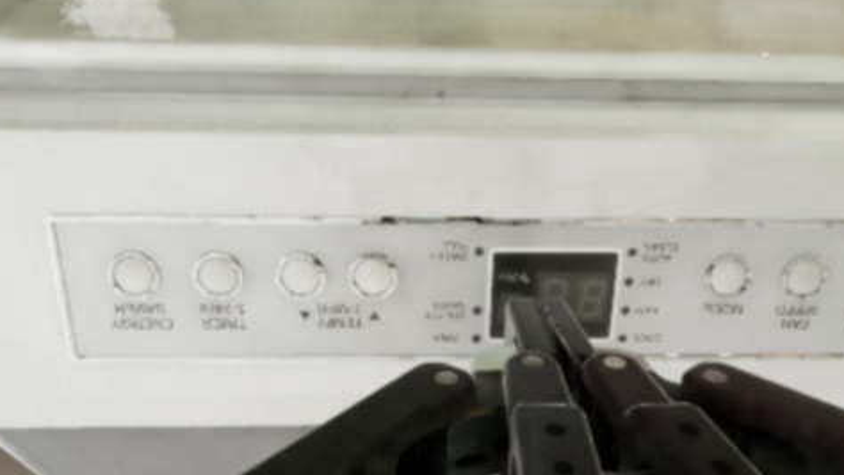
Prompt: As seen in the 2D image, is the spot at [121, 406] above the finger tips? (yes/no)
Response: no

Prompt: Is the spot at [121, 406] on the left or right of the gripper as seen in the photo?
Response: left

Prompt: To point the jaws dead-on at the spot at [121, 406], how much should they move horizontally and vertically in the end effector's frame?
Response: 13.1 centimetres to the left, then 3.7 centimetres down

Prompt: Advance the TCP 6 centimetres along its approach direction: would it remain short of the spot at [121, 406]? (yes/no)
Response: no

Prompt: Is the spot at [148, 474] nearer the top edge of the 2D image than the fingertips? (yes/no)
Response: no

